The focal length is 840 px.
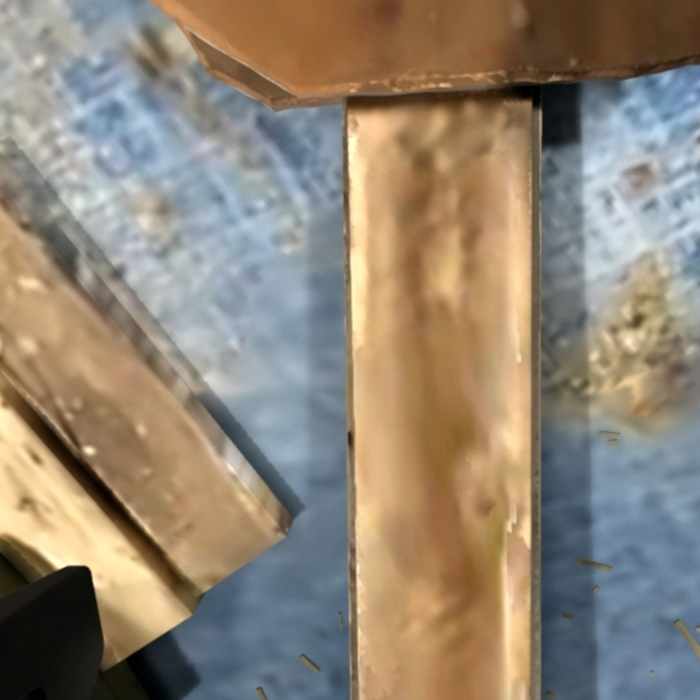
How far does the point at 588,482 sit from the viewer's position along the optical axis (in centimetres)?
33.5

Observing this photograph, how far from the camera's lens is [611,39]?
0.226 m

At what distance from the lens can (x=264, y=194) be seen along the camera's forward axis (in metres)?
0.319

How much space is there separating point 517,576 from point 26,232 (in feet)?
0.693

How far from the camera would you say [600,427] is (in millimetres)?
328

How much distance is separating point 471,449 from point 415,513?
0.089 feet

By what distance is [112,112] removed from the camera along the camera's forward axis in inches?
12.52

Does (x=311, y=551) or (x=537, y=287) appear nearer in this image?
(x=537, y=287)

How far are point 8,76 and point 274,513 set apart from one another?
0.630 ft

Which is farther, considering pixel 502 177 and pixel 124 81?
pixel 124 81

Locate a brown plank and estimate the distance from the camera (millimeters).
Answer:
(117,366), 330 millimeters

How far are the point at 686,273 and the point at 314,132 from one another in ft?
0.496

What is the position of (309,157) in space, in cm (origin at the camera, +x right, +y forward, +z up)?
(-1.5, 31.3, 7.2)

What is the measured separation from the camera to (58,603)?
4.24 inches

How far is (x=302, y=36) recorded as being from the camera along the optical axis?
0.784 feet

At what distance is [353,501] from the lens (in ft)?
0.930

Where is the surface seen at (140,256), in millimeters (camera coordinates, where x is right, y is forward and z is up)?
(-79, 332, 37)
